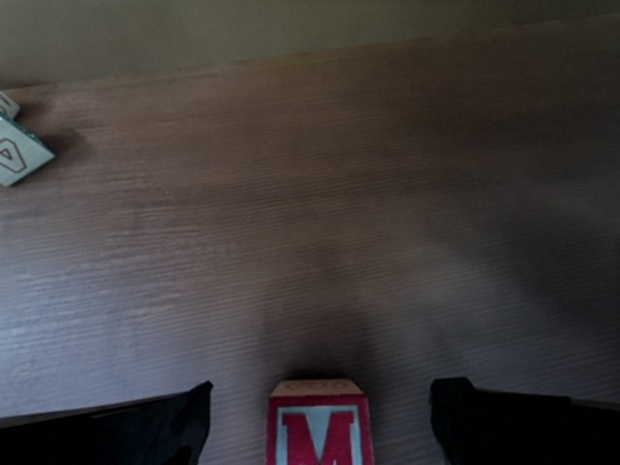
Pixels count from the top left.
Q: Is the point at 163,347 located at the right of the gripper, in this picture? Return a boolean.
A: False
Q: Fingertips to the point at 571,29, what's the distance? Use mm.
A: 351 mm.
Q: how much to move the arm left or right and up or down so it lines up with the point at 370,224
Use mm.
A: 30 mm to the right, 65 mm up.
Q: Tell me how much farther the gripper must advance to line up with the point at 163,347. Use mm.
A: 29 mm.
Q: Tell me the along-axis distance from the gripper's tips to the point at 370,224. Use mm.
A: 46 mm.
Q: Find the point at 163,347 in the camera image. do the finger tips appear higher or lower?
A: Lower.
